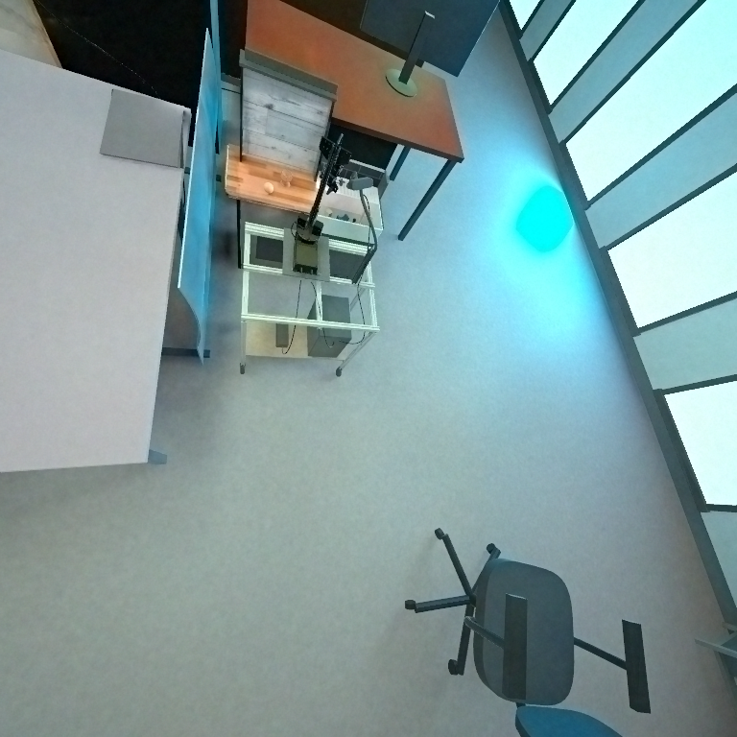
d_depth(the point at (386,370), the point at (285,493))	44 cm
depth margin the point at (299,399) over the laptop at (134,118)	63 cm
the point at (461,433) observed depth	200 cm
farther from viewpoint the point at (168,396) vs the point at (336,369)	the point at (336,369)
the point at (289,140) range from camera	135 cm
